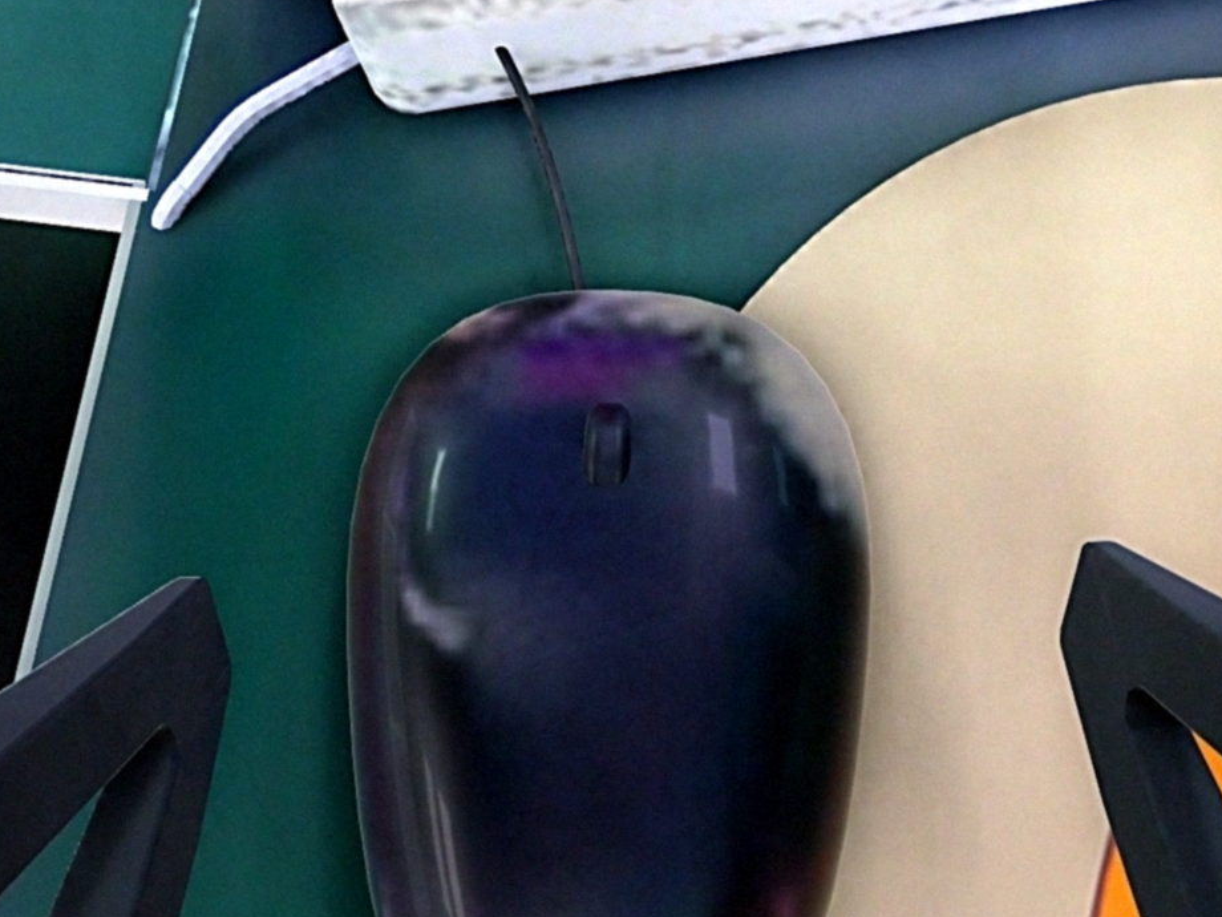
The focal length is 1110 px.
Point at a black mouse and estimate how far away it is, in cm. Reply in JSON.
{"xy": [630, 689], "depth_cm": 12.7}
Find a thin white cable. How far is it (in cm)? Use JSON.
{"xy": [287, 88], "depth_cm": 16.7}
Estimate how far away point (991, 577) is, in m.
0.16
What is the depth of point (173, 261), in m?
0.17
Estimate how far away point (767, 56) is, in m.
0.18
